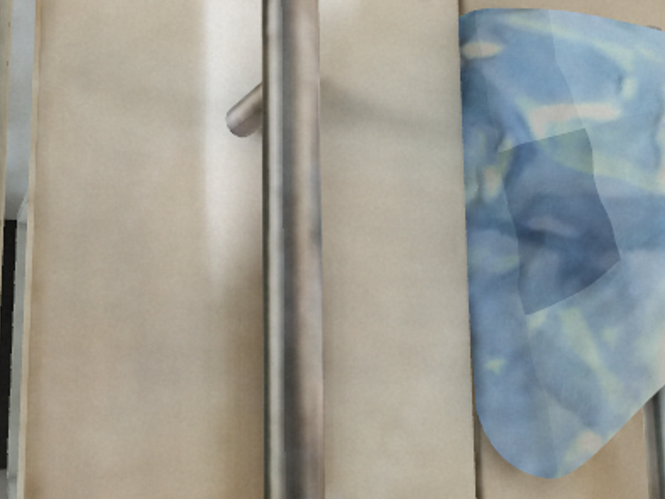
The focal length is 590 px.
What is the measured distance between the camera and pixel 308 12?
12.0cm

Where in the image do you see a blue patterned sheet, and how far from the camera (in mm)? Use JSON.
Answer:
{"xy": [662, 251], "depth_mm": 156}

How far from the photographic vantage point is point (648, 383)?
0.507ft

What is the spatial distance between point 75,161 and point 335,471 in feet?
0.314

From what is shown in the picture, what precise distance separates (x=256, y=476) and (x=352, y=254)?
60mm

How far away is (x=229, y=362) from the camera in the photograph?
13.4 cm

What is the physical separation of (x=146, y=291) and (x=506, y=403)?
0.107 m

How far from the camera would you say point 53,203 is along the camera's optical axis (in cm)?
11.7

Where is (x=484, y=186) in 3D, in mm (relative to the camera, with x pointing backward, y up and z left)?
(-182, 18, -43)

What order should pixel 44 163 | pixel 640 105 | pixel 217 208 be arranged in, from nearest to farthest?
pixel 44 163, pixel 217 208, pixel 640 105

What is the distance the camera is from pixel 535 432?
17.1 cm

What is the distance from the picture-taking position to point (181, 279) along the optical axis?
130 mm

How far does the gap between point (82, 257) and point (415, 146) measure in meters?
0.098

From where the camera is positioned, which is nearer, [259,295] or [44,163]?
[44,163]

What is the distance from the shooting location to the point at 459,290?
0.176 metres

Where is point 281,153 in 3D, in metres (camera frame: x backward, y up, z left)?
(-0.115, 0.018, 0.010)

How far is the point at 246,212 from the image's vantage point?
141 millimetres
